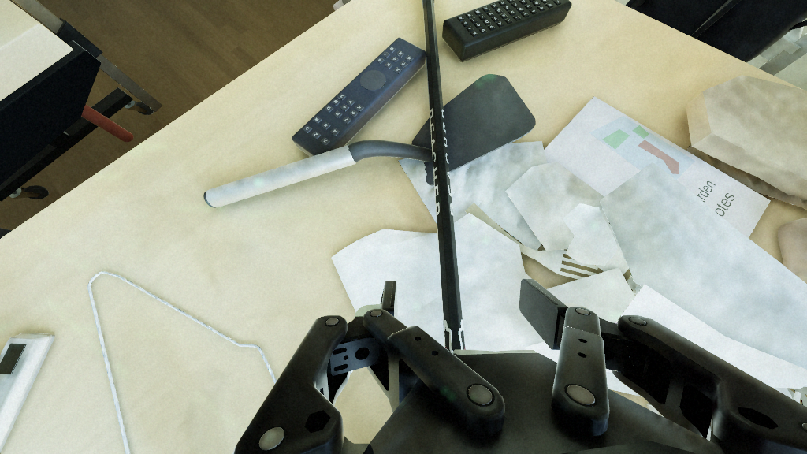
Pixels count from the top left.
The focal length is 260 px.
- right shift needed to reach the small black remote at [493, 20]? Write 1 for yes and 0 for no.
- 1
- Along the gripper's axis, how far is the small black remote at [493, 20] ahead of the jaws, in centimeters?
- 21.5 centimeters
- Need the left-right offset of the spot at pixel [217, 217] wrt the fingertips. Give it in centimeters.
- 23.7 centimeters left
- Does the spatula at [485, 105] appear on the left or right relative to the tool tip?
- right
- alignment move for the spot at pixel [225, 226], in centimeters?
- 22.4 centimeters left; 1.8 centimeters up
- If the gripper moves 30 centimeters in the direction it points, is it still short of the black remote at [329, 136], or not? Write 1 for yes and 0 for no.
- 0
